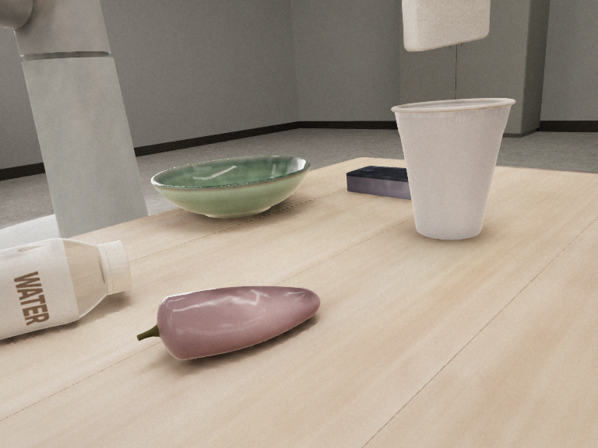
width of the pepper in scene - 1.5 inches.
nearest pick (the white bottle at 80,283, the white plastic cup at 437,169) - The white bottle.
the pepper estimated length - 4.4 inches.
